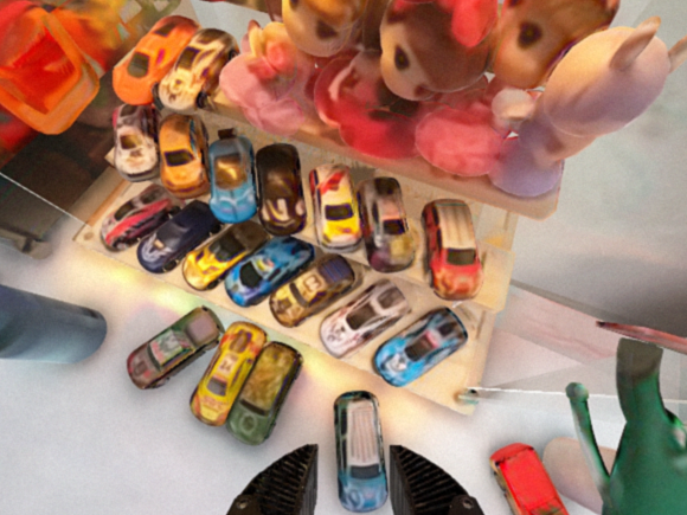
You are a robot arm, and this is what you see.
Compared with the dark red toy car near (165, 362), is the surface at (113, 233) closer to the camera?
No.
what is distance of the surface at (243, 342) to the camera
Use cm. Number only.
21.0
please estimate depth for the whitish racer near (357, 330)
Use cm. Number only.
19.7
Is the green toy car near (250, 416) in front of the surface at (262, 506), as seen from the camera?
No.
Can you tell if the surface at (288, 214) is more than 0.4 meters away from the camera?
No.
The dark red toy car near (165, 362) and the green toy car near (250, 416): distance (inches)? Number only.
2.7
